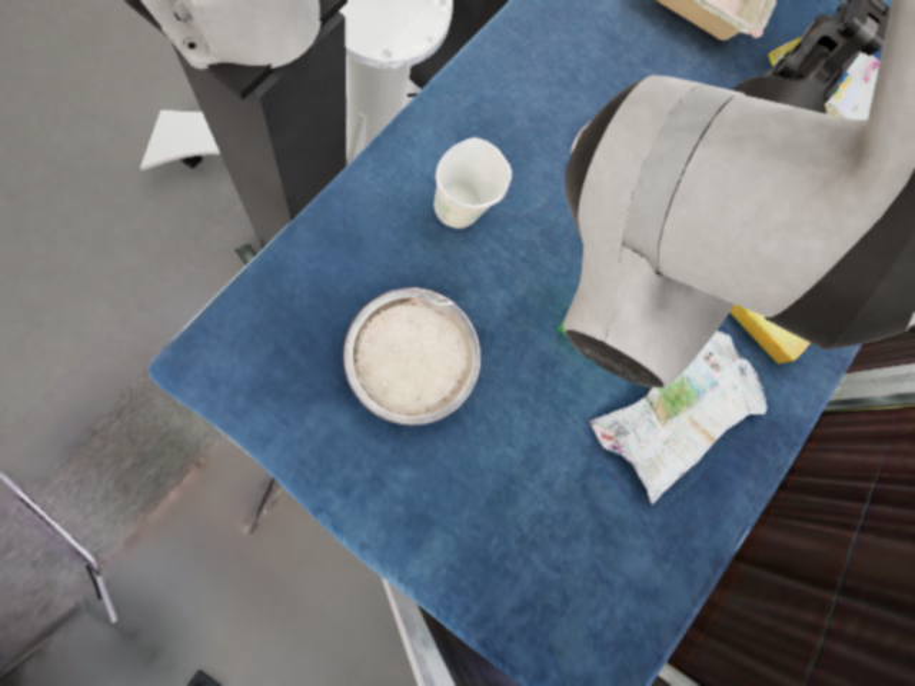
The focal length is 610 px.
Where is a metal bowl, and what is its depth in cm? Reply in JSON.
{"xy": [426, 322], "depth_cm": 61.6}
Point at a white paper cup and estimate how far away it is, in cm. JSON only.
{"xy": [458, 187], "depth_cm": 66.9}
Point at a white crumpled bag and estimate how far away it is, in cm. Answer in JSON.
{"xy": [691, 400], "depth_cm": 65.5}
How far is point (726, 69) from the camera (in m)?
0.765
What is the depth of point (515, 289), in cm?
66.7
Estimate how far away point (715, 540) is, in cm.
65.8
